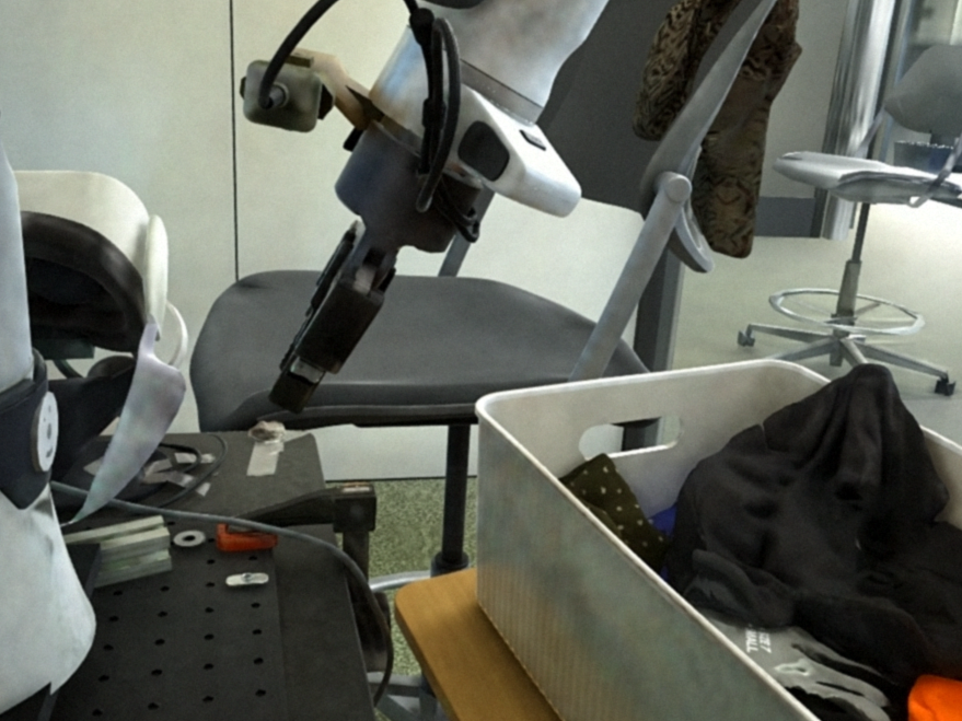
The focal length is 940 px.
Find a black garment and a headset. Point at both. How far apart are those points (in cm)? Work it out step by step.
Black garment: at (844, 567), depth: about 62.6 cm
Headset: at (71, 237), depth: about 57.4 cm
Gap across the image: about 53.3 cm
Depth gap = 62.6 - 57.4 = 5.2 cm
Distance = sqrt(gap across the image^2 + depth gap^2) = sqrt(53.3^2 + 5.2^2) = 53.6 cm
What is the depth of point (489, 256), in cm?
224.5
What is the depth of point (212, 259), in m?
2.10
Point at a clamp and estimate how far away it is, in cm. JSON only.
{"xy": [358, 501], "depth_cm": 60.9}
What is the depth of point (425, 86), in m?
0.49
